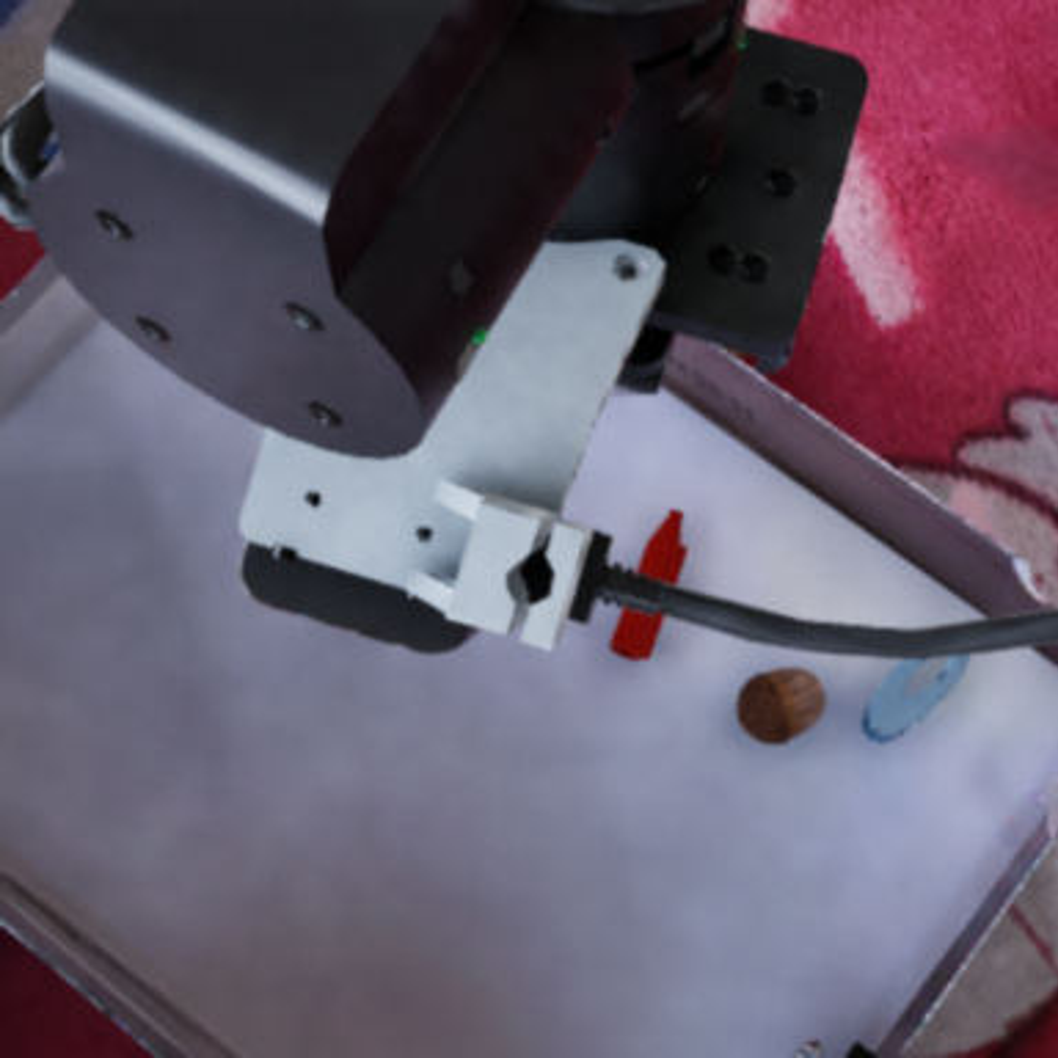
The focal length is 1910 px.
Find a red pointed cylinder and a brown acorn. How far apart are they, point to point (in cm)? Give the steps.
Red pointed cylinder: pixel (668, 535), depth ≈ 48.9 cm
Brown acorn: pixel (786, 709), depth ≈ 46.8 cm
Offset in the image plane ≈ 5.2 cm
Depth offset = 48.9 - 46.8 = 2.1 cm
Straight-line distance = √(offset in the image plane² + depth offset²) = √(5.2² + 2.1²) = 5.6 cm
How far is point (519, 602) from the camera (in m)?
0.31
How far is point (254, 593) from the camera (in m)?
0.33
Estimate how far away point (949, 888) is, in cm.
47.4
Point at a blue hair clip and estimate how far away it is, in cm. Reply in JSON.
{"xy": [885, 709], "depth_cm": 47.5}
